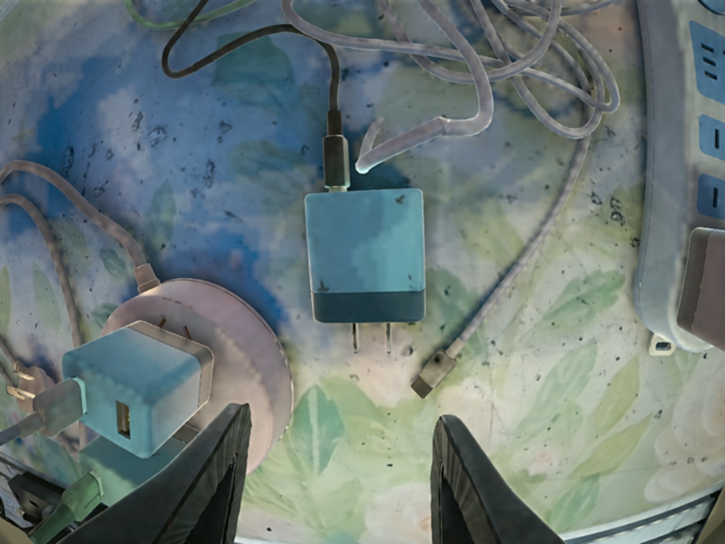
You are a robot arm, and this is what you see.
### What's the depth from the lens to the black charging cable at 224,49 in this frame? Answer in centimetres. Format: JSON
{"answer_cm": 10.9}

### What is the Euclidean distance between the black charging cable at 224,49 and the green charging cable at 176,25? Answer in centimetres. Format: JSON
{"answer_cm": 6.1}

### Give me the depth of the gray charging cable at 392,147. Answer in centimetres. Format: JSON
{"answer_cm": 7.5}

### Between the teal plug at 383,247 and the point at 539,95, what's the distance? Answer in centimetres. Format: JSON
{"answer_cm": 9.1}

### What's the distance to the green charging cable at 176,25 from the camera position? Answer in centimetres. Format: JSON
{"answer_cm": 13.5}

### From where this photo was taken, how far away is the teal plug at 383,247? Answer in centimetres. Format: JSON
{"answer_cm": 12.2}

